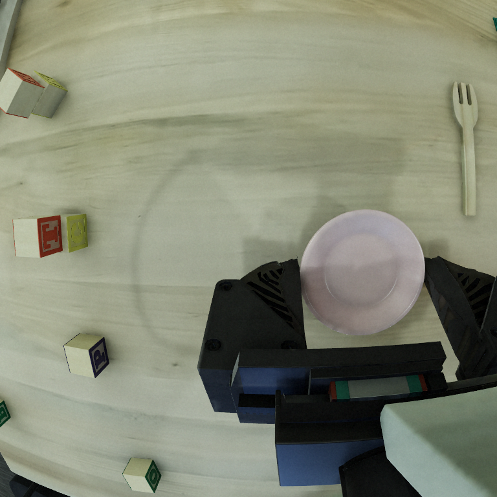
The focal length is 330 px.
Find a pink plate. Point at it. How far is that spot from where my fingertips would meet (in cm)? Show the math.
Where the fingertips would meet: pixel (362, 256), depth ≈ 20.1 cm
Pink plate: pixel (379, 261), depth ≈ 20.0 cm
Ahead = object depth − fingertip depth = 20.0 − 20.1 = -0.1 cm
Right of the fingertips ≈ 1.1 cm
Down from the fingertips ≈ 0.3 cm
Straight-line distance = √(ahead² + right² + down²) = √((-0.1)² + 1.1² + 0.3²) = 1.1 cm
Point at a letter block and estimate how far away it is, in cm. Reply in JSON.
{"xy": [16, 99], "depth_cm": 17.1}
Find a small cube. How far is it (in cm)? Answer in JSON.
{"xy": [87, 357], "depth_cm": 23.4}
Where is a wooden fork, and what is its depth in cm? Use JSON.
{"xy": [464, 113], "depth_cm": 22.6}
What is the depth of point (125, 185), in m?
0.24
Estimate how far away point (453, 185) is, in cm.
24.2
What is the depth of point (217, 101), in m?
0.23
